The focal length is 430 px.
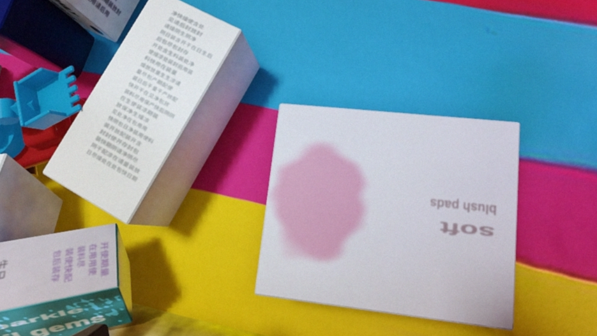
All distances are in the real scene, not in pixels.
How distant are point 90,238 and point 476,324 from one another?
14.1 cm

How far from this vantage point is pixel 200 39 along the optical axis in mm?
167

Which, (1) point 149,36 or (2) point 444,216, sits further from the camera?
(1) point 149,36

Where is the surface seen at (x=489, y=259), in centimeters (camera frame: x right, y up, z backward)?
(6.4, -3.1, -14.5)

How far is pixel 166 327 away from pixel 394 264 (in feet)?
0.329

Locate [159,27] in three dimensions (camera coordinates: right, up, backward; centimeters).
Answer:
(-5.5, 5.5, -17.0)

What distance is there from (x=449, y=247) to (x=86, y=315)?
0.437 feet

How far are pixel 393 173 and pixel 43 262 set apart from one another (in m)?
0.129

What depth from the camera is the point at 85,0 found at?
183 mm

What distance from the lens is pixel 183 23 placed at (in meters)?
0.169

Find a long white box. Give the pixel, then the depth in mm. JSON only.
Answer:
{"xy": [159, 71], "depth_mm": 167}

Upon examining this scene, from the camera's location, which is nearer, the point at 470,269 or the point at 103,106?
the point at 470,269

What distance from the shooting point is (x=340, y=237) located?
15.2cm

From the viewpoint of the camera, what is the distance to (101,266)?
6.23 inches

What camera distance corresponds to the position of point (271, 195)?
15.7 centimetres

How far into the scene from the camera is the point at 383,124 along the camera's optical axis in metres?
0.156

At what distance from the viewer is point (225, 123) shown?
196 millimetres
